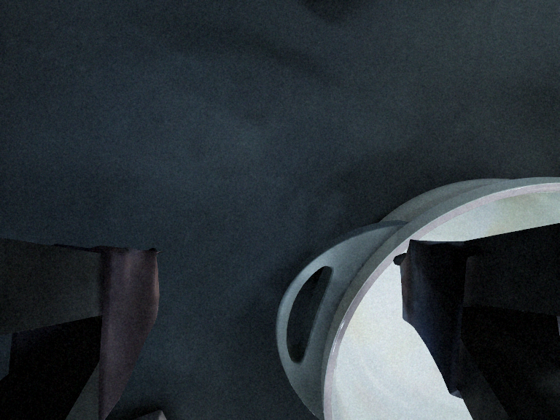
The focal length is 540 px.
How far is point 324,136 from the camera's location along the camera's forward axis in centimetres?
19.5

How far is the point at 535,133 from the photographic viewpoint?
0.19m

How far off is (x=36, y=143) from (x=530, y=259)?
0.18 m

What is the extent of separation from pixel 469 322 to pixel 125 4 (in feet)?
0.51

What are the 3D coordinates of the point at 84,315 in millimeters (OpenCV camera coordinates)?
(-27, 14, 74)

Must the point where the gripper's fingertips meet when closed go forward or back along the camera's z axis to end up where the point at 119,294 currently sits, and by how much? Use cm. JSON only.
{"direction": "back", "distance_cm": 2.5}

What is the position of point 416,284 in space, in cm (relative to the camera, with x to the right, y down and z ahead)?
(2.4, 1.3, 9.7)

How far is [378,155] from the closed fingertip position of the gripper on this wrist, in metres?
0.10

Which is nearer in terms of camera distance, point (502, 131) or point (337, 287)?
point (337, 287)

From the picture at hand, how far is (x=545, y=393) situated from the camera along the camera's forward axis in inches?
2.80

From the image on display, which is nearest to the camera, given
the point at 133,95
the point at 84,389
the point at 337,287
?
the point at 84,389

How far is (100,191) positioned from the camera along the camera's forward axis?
19.9 cm

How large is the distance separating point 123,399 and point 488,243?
185mm

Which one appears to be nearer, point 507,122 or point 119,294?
point 119,294

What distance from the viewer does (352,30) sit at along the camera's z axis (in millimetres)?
187

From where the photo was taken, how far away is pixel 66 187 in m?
0.20

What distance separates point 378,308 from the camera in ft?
0.67

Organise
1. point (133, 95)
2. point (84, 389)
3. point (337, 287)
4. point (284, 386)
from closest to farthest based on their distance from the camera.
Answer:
point (84, 389), point (337, 287), point (133, 95), point (284, 386)

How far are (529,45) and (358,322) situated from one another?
0.381 feet

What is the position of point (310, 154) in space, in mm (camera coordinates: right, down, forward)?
(11, -20, 196)

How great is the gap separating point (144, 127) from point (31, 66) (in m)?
0.04

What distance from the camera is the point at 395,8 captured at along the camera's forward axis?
18.5 centimetres

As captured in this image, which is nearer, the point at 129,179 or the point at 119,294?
the point at 119,294

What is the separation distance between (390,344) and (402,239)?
0.08 m

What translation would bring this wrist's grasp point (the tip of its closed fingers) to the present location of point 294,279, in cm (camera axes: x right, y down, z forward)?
(0.4, 0.8, 4.2)

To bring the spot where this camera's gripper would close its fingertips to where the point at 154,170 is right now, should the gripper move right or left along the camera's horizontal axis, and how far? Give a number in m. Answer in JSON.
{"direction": "left", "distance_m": 0.045}

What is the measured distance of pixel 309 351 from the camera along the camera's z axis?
15.6 cm
